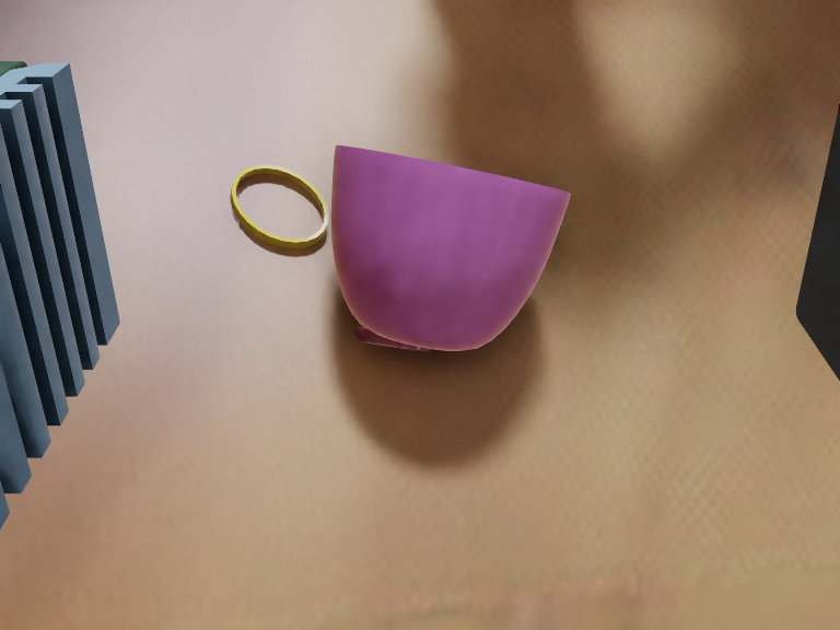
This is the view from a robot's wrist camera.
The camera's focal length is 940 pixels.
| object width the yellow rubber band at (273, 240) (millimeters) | 18 |
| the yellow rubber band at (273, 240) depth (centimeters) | 16.0 |
